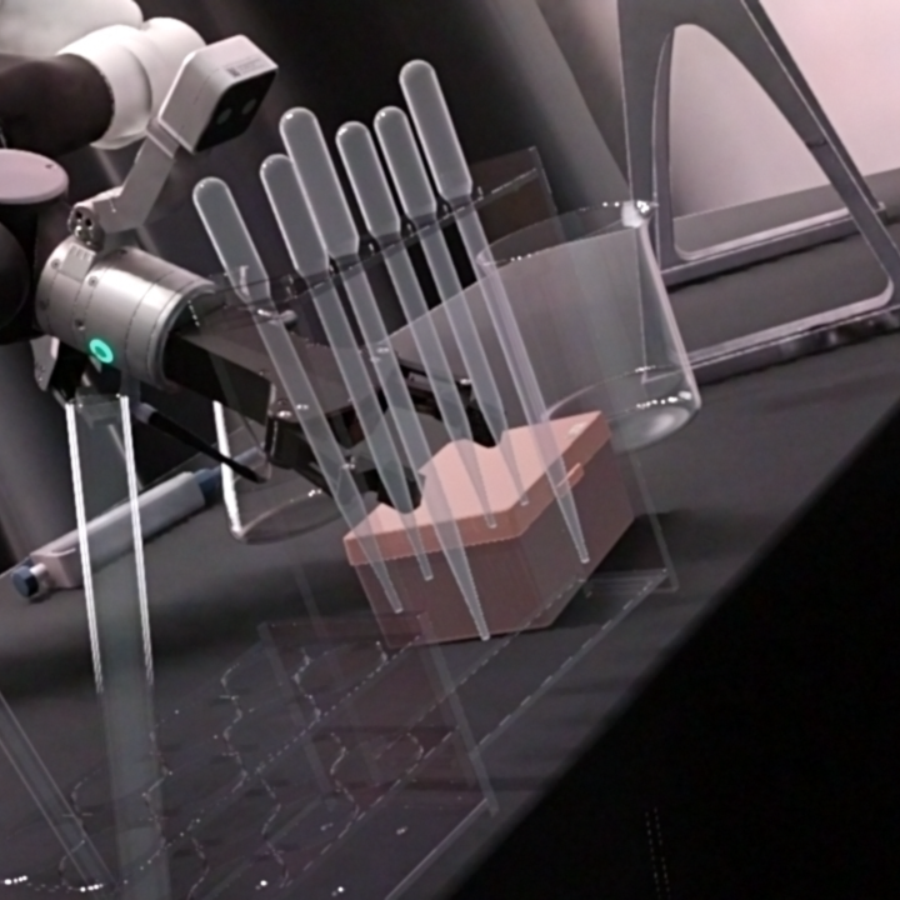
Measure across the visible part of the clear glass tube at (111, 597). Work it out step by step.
Physical size ~ 1.7 cm
Edge pixels: (86, 600), (146, 594)
Size in pixels = sqrt((146 - 86)**2 + (600 - 594)**2) = 60 px
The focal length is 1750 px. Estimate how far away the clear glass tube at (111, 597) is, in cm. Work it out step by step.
Depth = focal length * physical size / size in pixels = 1750 * 1.7 / 60 = 49.6 cm
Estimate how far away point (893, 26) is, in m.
1.694
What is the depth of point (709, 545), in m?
0.749
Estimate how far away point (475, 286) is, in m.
1.567
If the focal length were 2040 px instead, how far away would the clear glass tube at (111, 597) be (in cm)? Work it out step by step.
Depth = focal length * physical size / size in pixels = 2040 * 1.7 / 60 = 57.8 cm
